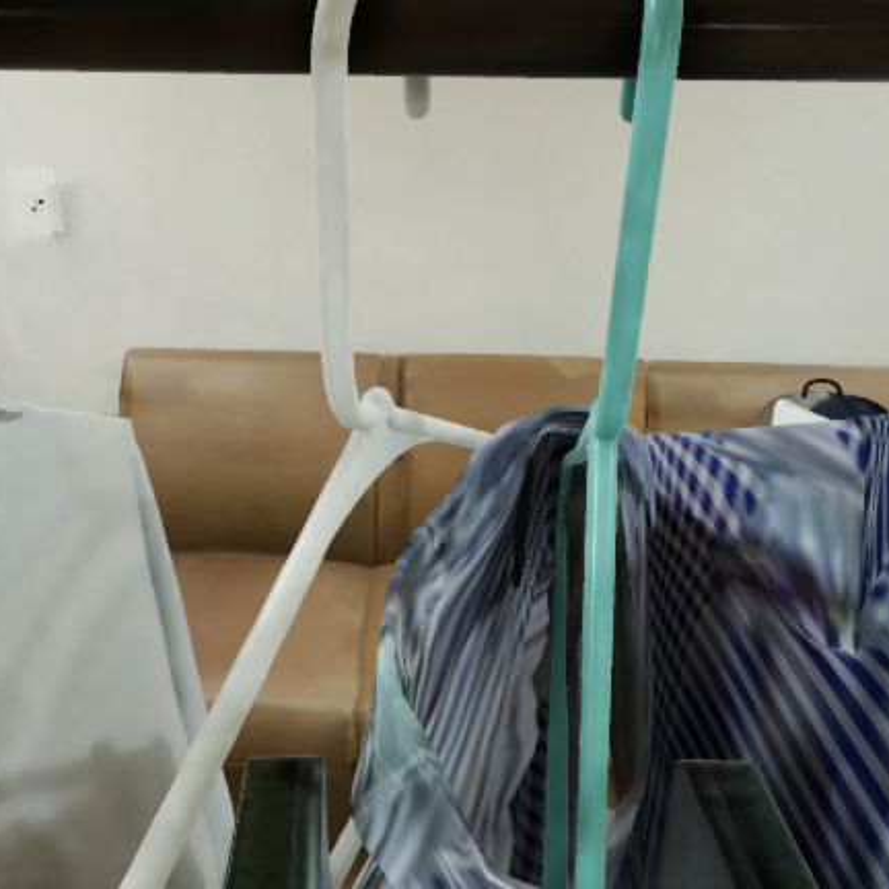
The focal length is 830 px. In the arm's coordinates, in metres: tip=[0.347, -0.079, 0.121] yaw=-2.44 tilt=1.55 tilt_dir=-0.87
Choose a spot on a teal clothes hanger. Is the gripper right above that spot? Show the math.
Teal clothes hanger: at (649, 89)
Spot straight below the gripper: below the picture
Error right in the picture ≈ 0.037 m
Error up in the picture ≈ 0.103 m
Picture right, in the arm's axes = (cos(yaw), sin(yaw)) = (cos(-2.44), sin(-2.44)) = (-0.764, -0.645)
Picture up, in the arm's axes = (-sin(yaw), cos(yaw)) = (0.645, -0.764)
Move = error right × picture right + error up × picture up = 0.037 × (-0.764, -0.645) + 0.103 × (0.645, -0.764) = (0.038, -0.103) m
Goal = tip + move = (0.347, -0.079) + (0.038, -0.103) = (0.385, -0.182) m
Length of the move = √(0.038² + (-0.103)²) = 0.110 m
Lined up (within 0.02 m)? 0.110 ≥ 0.02, so no
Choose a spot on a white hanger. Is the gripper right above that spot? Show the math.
White hanger: at (161, 848)
Spot straight below the gripper: below the picture
Error right in the picture ≈ -0.049 m
Error up in the picture ≈ 0.041 m
Picture right, in the arm's axes = (cos(yaw), sin(yaw)) = (cos(-2.44), sin(-2.44)) = (-0.764, -0.645)
Picture up, in the arm's axes = (-sin(yaw), cos(yaw)) = (0.645, -0.764)
Move = error right × picture right + error up × picture up = -0.049 × (-0.764, -0.645) + 0.041 × (0.645, -0.764) = (0.064, 0.000) m
Goal = tip + move = (0.347, -0.079) + (0.064, 0.000) = (0.411, -0.079) m
Length of the move = √(0.064² + 0.000²) = 0.064 m
Lined up (within 0.02 m)? 0.064 ≥ 0.02, so no
